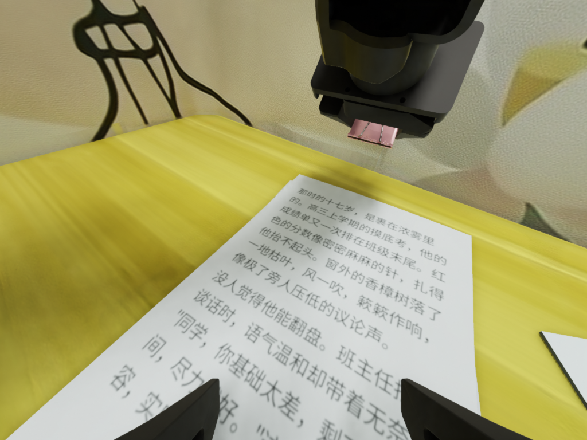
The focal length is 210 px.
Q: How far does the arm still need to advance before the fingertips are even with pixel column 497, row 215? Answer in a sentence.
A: Moving straight along its axis, the tool tip reaches the level of pixel column 497, row 215 after 18.4 centimetres.
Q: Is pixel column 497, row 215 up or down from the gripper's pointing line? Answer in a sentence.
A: In the end effector's frame, the vertical direction toward pixel column 497, row 215 is up.
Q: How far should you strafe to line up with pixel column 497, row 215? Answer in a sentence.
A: To be in line with pixel column 497, row 215, the fingertips should slide 24.9 centimetres to the right.
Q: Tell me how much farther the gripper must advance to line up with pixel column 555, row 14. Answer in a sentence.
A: Pixel column 555, row 14 lies ahead of the gripper tips, along the gripper axis, by 8.9 centimetres.
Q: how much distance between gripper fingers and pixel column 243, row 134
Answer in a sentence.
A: The gap between the jaw tips and pixel column 243, row 134 is about 39.8 centimetres.
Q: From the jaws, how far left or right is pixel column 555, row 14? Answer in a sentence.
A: The lateral shift required before the jaws line up with pixel column 555, row 14 is 20.2 centimetres to the right.
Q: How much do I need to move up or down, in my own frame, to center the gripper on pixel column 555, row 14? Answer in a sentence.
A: In the end effector frame, the vertical misalignment between the approach axis and pixel column 555, row 14 is 23.2 centimetres up.
